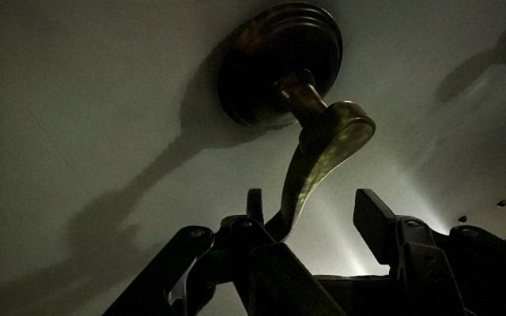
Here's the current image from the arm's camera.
Distance the end effector must still advance to draw level with the spot at (455, 182)?
[A] 38.5 cm
[B] 20.6 cm
[C] 72.2 cm
B
my fingertips and the spot at (145, 225), less than 6 cm apart?
[A] No
[B] Yes
A
Is the gripper to the left of the spot at (374, 186) in the image?
[A] No
[B] Yes
B
Going 5.2 cm along the direction the fingers point: short of the spot at (374, 186) still?
[A] Yes
[B] No
A
Quick one: lateral offset from the jaws to the spot at (455, 182)?
[A] right by 22.5 cm
[B] left by 22.5 cm
A
